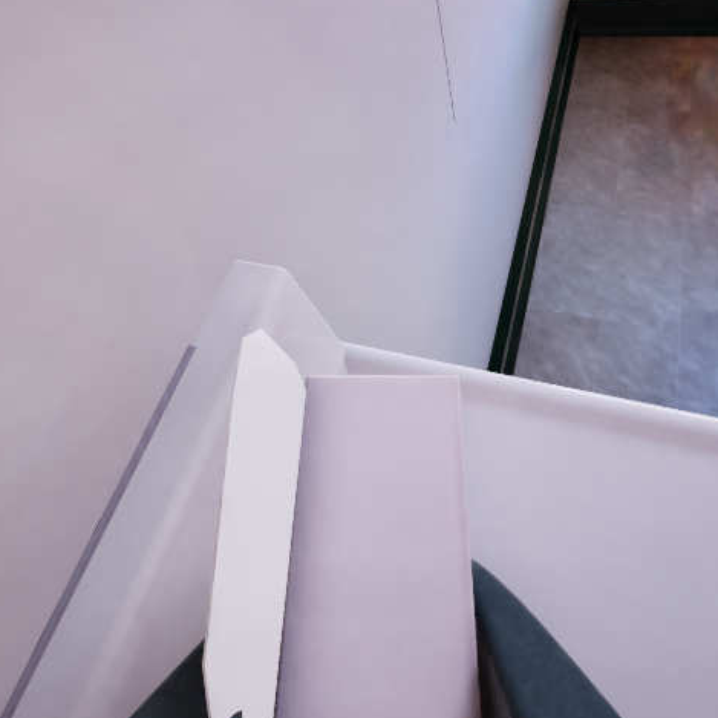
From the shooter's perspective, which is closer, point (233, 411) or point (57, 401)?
point (233, 411)

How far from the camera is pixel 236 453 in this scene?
0.283 feet

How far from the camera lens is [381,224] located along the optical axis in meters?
0.289

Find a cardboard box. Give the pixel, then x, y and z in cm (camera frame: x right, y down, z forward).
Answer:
(314,528), at (-0.9, 3.5, 10.5)

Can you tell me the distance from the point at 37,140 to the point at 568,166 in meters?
1.312

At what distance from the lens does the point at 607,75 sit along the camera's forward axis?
1.245 metres

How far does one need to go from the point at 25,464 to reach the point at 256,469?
66 millimetres

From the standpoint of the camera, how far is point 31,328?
11.4cm

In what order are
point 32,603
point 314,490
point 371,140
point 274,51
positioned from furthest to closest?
point 371,140
point 274,51
point 32,603
point 314,490

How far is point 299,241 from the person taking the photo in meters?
0.207

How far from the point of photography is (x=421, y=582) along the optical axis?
0.327ft

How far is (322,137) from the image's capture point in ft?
0.675

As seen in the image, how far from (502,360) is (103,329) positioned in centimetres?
88.4

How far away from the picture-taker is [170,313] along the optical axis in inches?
5.91

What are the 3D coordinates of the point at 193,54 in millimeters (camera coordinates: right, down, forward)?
(-48, -90, 134)

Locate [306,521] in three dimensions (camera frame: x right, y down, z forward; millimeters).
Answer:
(-11, 34, 106)

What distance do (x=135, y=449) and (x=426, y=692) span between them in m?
0.104

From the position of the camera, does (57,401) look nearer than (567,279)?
Yes
